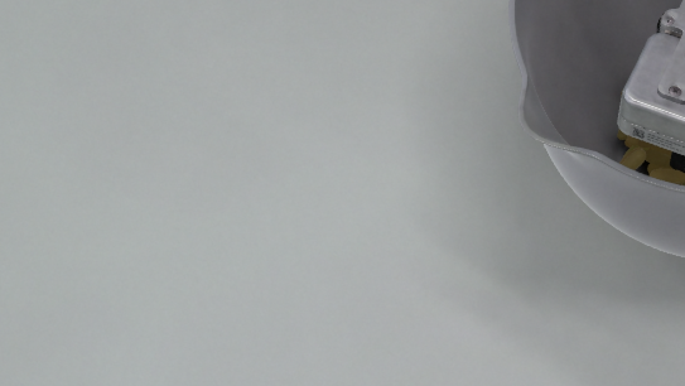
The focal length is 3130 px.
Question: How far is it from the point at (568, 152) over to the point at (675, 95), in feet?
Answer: 0.5 feet

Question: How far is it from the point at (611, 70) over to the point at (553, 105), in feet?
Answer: 0.2 feet

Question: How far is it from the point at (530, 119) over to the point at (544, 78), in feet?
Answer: 0.3 feet

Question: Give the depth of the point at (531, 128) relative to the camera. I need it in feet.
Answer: 4.6 feet

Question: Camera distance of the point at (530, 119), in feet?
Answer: 4.7 feet

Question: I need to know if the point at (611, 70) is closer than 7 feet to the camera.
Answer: yes

